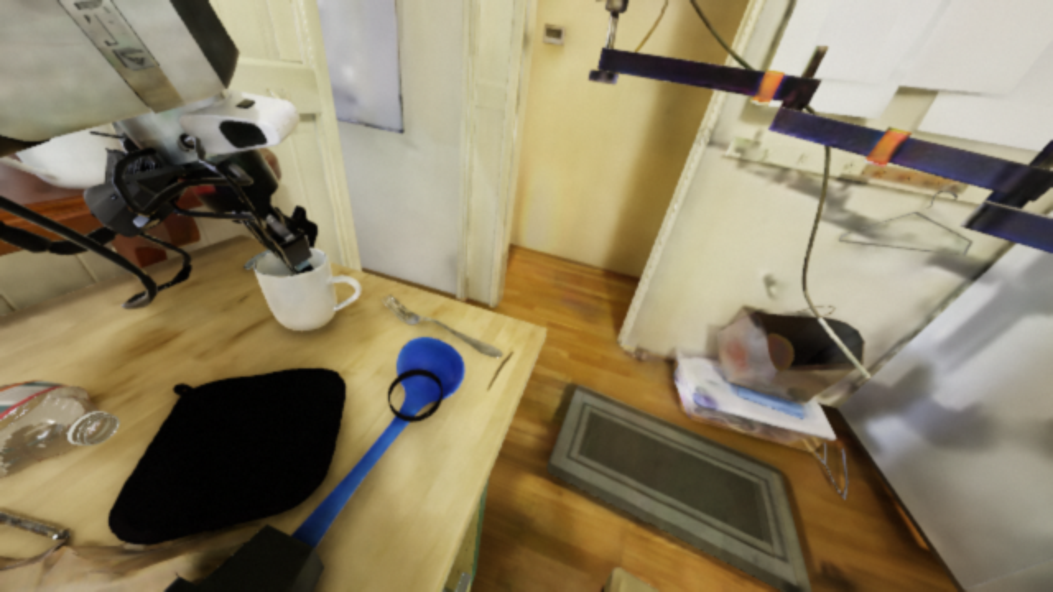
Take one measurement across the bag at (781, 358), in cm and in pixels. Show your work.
Real size ≈ 49.3 cm
Edges: (750, 314), (809, 399)
Size in the image = √((809 - 750)² + (399 - 314)²) = 103 px
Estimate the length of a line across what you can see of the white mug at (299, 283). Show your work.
Real size ≈ 9.4 cm
Edges: (270, 308), (328, 261)
Size in the image = √((328 - 270)² + (308 - 261)²) = 75 px
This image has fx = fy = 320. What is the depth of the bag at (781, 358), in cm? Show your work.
Depth = focal length · real size / size in the image = 320 · 49.3 / 103 = 153.2 cm
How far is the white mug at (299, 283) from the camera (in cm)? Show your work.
Depth = focal length · real size / size in the image = 320 · 9.4 / 75 = 40.1 cm
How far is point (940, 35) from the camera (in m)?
0.99
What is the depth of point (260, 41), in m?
0.65
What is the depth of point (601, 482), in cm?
126.0
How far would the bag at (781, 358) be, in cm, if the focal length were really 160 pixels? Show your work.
Depth = focal length · real size / size in the image = 160 · 49.3 / 103 = 76.6 cm
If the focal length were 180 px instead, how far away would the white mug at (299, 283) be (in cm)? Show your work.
Depth = focal length · real size / size in the image = 180 · 9.4 / 75 = 22.6 cm
